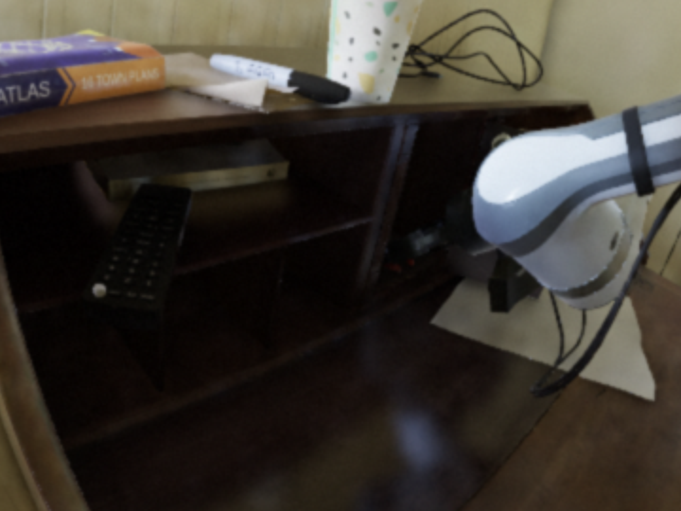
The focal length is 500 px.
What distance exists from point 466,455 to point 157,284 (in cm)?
31.1

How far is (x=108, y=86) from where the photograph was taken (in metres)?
0.298

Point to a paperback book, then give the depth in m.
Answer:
[95,72], 0.285 m

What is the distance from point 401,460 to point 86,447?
0.860 ft

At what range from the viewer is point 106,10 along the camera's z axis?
46.7 centimetres

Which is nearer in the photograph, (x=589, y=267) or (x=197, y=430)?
(x=589, y=267)

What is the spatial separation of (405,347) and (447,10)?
69.2cm

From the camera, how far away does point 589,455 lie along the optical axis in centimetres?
44.6

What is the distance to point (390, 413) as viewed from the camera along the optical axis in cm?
46.3

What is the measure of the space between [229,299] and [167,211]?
0.171 m

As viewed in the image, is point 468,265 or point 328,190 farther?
point 468,265

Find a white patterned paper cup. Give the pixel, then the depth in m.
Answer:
(358, 19), 0.381 m

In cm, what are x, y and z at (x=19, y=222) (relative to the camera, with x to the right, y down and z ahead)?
(-26.3, -1.9, 35.4)

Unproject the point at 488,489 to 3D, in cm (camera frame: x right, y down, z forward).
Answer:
(12.9, 20.8, 39.9)

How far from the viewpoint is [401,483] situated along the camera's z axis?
39.4 centimetres

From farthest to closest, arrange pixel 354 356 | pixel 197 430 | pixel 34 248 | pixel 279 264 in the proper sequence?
pixel 354 356 → pixel 279 264 → pixel 197 430 → pixel 34 248

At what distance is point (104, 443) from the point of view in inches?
14.14

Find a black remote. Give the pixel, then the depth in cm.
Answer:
[122,298], 27.7 cm

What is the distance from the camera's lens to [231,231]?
42.4 cm

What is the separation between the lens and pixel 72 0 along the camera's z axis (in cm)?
43.3
